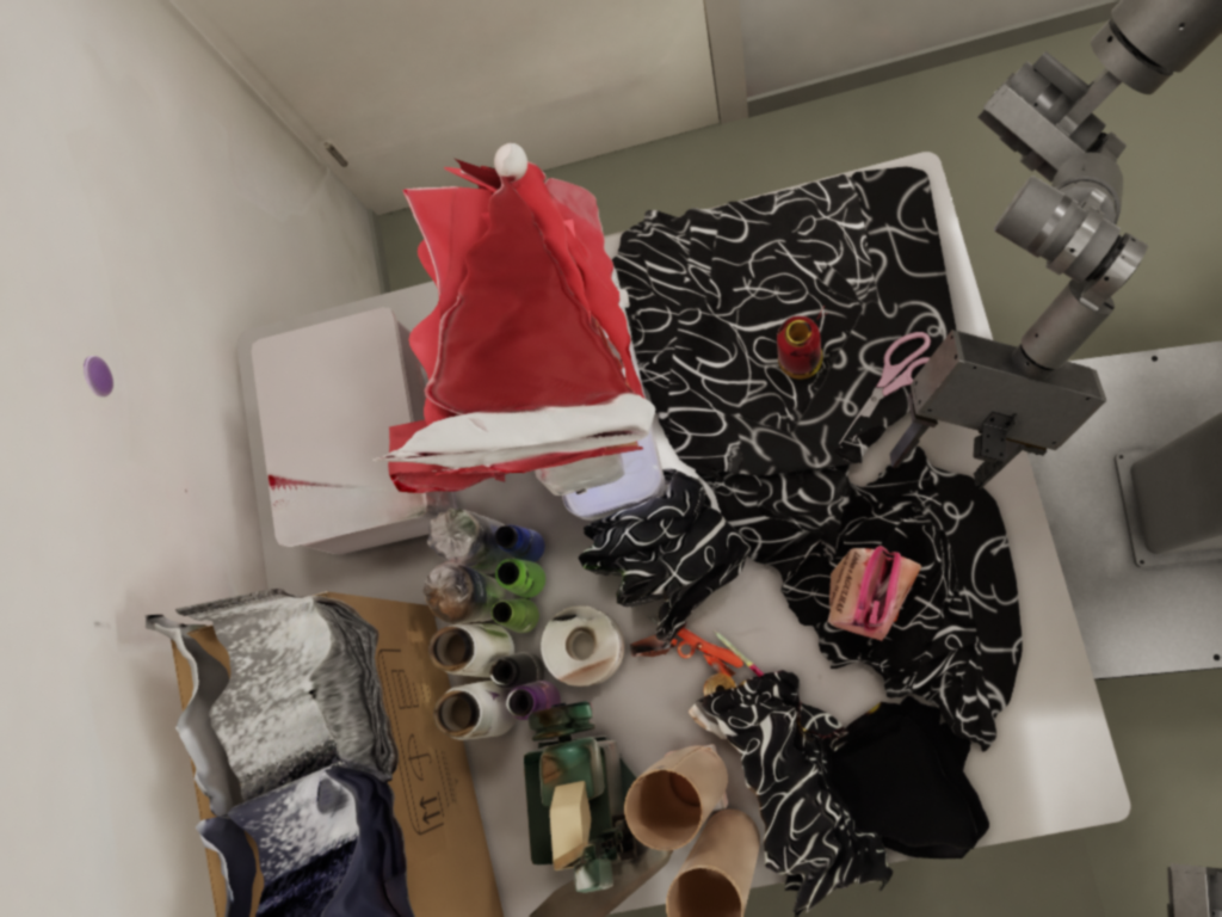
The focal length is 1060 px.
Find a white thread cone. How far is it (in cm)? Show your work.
Location: (473, 651)
Edges: (471, 624), (471, 675)
Size in the image = 675 − 624 = 51 px
Real size ≈ 6.3 cm
Distance from the camera = focal length × real size ÷ size in the image = 1060 × 6.3 ÷ 51 = 130.9 cm
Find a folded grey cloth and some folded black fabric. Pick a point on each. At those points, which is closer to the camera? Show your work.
Folded grey cloth: pixel (301, 678), depth ≈ 104.2 cm
Folded black fabric: pixel (908, 793), depth ≈ 126.6 cm
Comparison: 104.2 < 126.6
Closer to the camera: folded grey cloth
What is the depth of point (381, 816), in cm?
104.2
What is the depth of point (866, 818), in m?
1.280
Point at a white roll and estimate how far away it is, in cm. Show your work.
Location: (596, 642)
Edges: (540, 645), (624, 645)
Size in the image = 624 − 540 = 84 px
Real size ≈ 10.7 cm
Distance from the camera = focal length × real size ÷ size in the image = 1060 × 10.7 ÷ 84 = 135.0 cm
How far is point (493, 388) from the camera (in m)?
1.145
